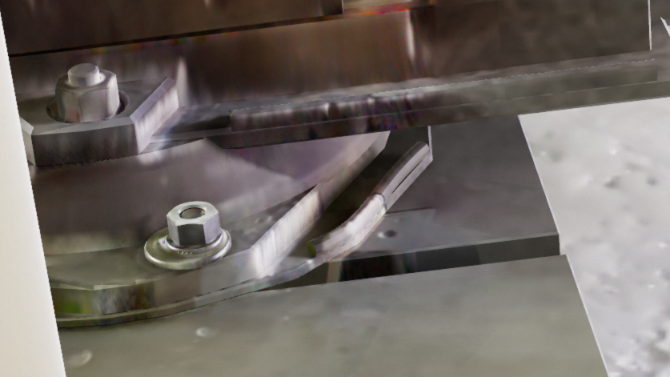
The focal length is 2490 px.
[request] Does the silver nut at (191, 227) surpass 0.01 m in width?
[reply] Yes.
